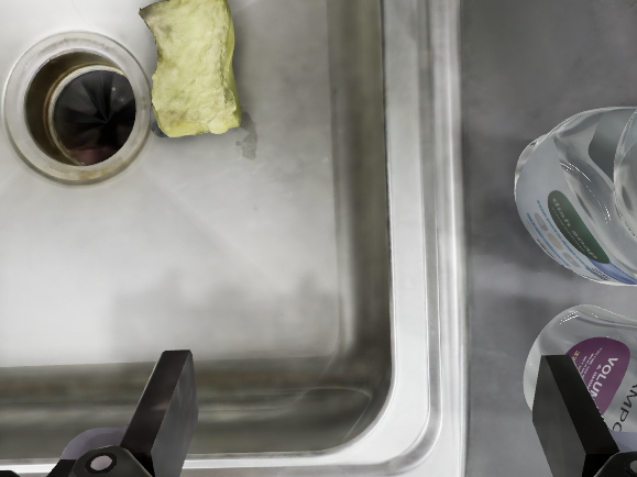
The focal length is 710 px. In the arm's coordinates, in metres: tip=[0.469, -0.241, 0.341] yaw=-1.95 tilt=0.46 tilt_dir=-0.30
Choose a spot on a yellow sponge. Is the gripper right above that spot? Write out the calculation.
Yellow sponge: pixel (193, 109)
Spot straight below the gripper: (375, 292)
Error right in the picture ≈ -0.130 m
Error up in the picture ≈ 0.132 m
Picture right, in the arm's axes = (cos(yaw), sin(yaw)) = (cos(-1.95), sin(-1.95)) = (-0.370, -0.929)
Picture up, in the arm's axes = (-sin(yaw), cos(yaw)) = (0.929, -0.370)
Move = error right · picture right + error up · picture up = -0.130 · (-0.370, -0.929) + 0.132 · (0.929, -0.370) = (0.171, 0.072) m
New position = tip + move = (0.469, -0.241) + (0.171, 0.072) = (0.640, -0.169) m
Distance to move = √(0.171² + 0.072²) = 0.186 m
Lined up (within 0.02 m)? 0.186 ≥ 0.02, so no
